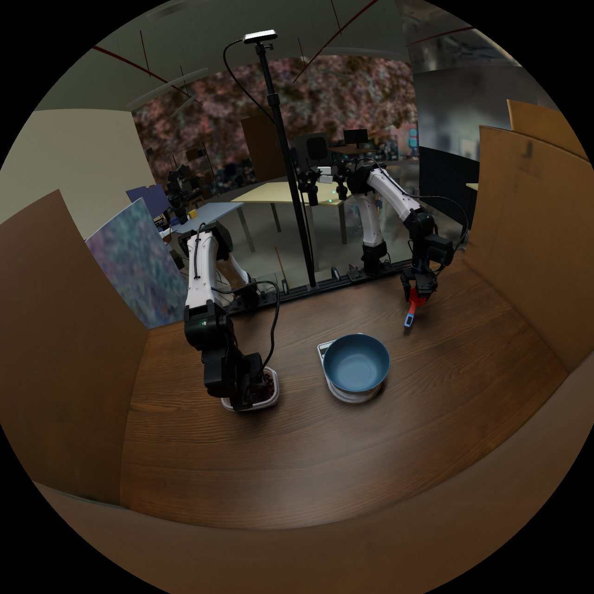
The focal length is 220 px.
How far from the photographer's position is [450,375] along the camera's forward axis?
0.513 meters

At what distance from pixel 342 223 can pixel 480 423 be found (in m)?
2.260

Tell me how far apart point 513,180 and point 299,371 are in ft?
3.203

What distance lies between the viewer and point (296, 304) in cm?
85.5

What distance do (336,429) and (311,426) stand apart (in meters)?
0.066

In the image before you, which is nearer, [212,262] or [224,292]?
[224,292]

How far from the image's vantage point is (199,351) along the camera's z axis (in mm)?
764

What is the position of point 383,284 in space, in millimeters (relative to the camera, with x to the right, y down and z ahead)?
(345, -51, 845)

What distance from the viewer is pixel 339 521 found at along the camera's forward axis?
0.992 ft

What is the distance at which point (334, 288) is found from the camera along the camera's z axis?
0.874 meters

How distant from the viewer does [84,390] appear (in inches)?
16.95

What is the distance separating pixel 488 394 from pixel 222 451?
2.536 feet

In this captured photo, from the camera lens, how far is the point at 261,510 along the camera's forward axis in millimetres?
353

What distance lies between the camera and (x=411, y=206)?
524 mm

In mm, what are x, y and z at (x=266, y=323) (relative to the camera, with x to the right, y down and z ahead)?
(-114, 97, 813)

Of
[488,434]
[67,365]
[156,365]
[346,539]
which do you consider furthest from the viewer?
[156,365]

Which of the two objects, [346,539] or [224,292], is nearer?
[346,539]
